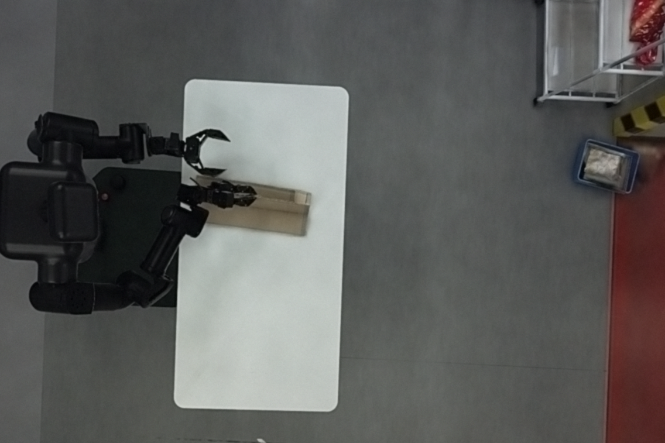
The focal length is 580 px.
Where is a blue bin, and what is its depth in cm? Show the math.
Pixel: (590, 169)
Opposite edges: (577, 158), (635, 174)
Size in the image = √((635 − 577)² + (174 − 158)²) = 60 px
Actual size ≈ 29.8 cm
Distance from the camera = focal length × actual size ÷ size in the image = 580 × 29.8 ÷ 60 = 288.1 cm
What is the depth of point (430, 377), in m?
2.942
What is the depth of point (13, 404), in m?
2.821
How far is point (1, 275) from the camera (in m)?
2.818
